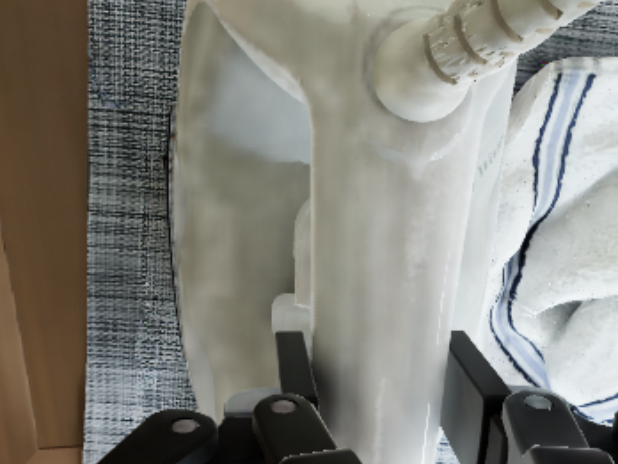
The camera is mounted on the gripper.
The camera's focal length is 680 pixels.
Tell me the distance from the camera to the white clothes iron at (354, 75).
The depth of the white clothes iron at (354, 75) is 12.9 cm.
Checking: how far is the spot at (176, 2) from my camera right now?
Along the camera's viewing axis, the spot at (176, 2) is 29.8 cm out.
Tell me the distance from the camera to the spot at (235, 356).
In camera coordinates, the spot at (235, 356) has a depth of 23.5 cm.
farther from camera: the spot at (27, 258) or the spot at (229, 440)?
Of the pair the spot at (27, 258) and the spot at (229, 440), the one farther out is the spot at (27, 258).
